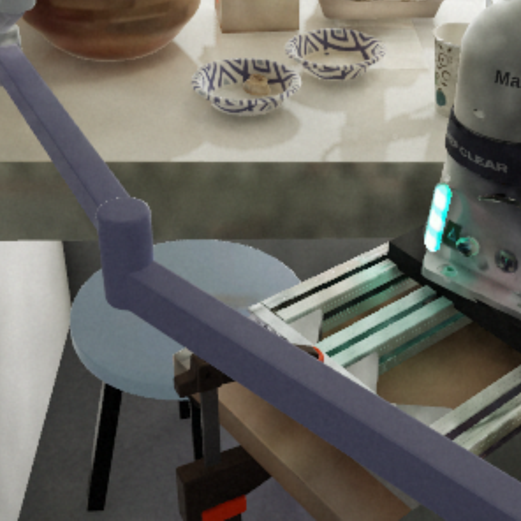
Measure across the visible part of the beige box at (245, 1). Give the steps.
True size: about 13.8 cm
Edges: (214, 3), (298, 0)
Apparent size = sqrt((298 - 214)^2 + (3 - 0)^2) = 84 px
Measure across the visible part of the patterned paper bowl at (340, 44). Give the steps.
True size: about 14.6 cm
Edges: (285, 54), (385, 54)
Apparent size = 385 - 285 = 100 px
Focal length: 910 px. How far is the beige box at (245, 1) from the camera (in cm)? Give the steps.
Depth = focal length * true size / apparent size = 910 * 13.8 / 84 = 149.5 cm
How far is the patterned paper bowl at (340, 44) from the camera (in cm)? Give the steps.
Depth = focal length * true size / apparent size = 910 * 14.6 / 100 = 132.9 cm
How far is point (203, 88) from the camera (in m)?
1.223
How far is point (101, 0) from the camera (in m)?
1.249
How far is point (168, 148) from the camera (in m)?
1.152
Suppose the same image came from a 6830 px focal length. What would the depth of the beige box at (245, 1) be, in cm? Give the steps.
Depth = focal length * true size / apparent size = 6830 * 13.8 / 84 = 1122.1 cm
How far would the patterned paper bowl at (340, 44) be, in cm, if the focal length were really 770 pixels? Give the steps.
Depth = focal length * true size / apparent size = 770 * 14.6 / 100 = 112.4 cm
